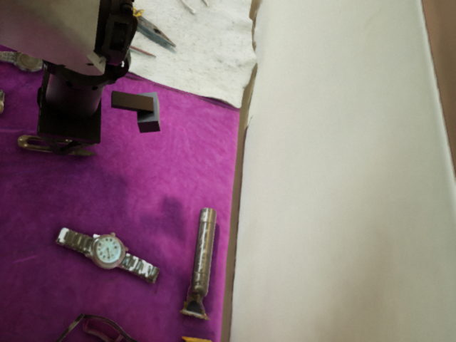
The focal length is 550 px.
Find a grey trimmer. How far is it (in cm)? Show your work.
Pixel: (203, 261)
Edge pixels: (196, 299), (210, 208)
Apparent span = √((210 − 196)² + (299 − 208)²) = 92 px
True span ≈ 12.1 cm
Depth = focal length × true span ÷ apparent span = 550 × 12.1 ÷ 92 = 72.3 cm
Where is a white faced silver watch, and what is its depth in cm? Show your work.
Pixel: (115, 256)
Edge pixels: (68, 228), (156, 276)
Apparent span = √((156 − 68)² + (276 − 228)²) = 100 px
True span ≈ 11.9 cm
Depth = focal length × true span ÷ apparent span = 550 × 11.9 ÷ 100 = 65.5 cm
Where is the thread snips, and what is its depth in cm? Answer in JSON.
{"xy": [23, 143], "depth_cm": 67.3}
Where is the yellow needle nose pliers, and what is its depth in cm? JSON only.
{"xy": [154, 33], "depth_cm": 85.0}
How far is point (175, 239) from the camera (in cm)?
70.6
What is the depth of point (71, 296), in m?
0.62
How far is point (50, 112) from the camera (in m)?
0.60
